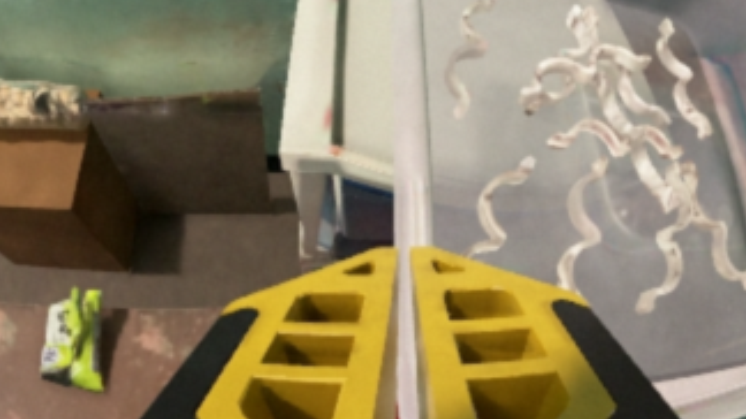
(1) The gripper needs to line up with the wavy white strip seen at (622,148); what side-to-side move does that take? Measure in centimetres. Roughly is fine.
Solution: Right by 10 cm
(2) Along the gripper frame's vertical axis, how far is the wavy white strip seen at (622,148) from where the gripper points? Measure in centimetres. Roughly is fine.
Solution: Down by 3 cm
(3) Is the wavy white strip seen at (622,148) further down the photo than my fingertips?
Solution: No
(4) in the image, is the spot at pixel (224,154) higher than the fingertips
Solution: Yes
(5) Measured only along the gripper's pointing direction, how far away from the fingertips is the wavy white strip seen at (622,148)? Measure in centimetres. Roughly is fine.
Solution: 10 cm
